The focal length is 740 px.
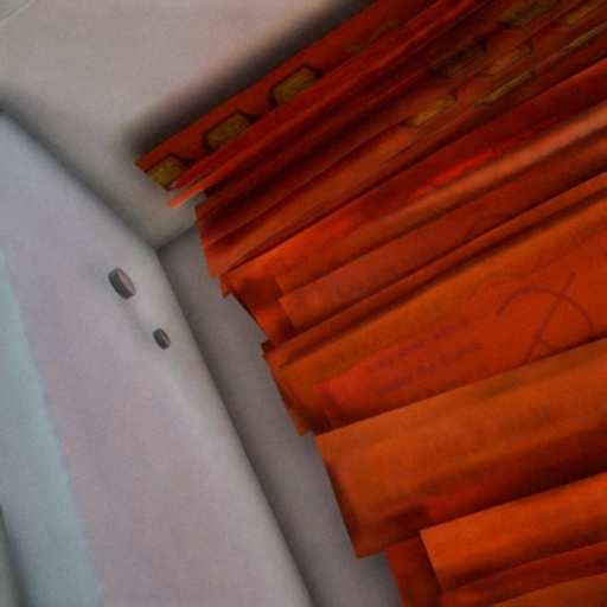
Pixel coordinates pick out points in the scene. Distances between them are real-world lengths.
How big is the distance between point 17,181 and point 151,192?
0.07 metres

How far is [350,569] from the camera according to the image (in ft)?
0.65

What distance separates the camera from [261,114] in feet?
0.79

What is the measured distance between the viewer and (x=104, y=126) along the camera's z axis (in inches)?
8.83

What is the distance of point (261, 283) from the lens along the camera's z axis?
192mm

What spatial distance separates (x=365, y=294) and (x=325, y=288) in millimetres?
10

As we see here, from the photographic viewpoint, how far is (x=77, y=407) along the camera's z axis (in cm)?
13.9

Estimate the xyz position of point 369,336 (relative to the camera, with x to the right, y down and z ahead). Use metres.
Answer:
(0.016, 0.008, 0.176)

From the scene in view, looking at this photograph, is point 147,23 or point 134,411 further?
point 147,23

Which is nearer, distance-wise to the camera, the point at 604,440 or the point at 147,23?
the point at 604,440

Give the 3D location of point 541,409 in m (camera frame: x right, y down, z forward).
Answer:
(0.052, 0.023, 0.161)

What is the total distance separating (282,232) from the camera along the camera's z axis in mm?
206

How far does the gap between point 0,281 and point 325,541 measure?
11.2 centimetres

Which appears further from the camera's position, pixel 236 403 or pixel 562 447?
pixel 236 403

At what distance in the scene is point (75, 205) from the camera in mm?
215

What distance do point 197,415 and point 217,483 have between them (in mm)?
24

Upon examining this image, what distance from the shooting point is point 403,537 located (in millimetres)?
168
